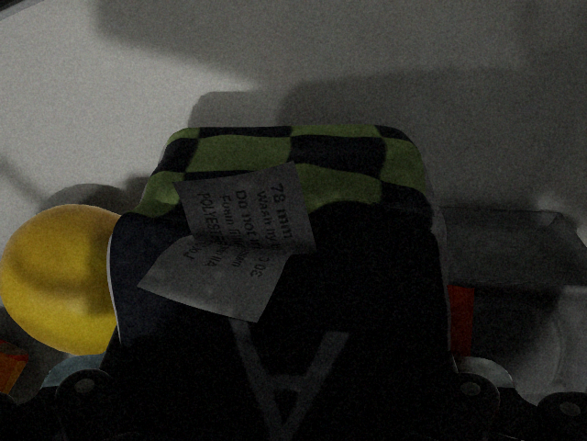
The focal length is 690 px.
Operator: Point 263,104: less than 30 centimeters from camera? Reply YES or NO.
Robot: YES
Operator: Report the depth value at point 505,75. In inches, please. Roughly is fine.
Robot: Seen from the camera, point 505,75 lies at a depth of 10 inches.
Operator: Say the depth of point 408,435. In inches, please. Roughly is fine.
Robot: Point 408,435 is at a depth of 5 inches.
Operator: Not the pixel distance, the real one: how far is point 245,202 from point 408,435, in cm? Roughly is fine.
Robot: The real-world distance between point 245,202 and point 408,435 is approximately 5 centimeters.
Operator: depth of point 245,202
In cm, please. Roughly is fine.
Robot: In this image, the depth of point 245,202 is roughly 12 centimeters.
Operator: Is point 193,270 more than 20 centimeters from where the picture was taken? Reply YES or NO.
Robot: NO
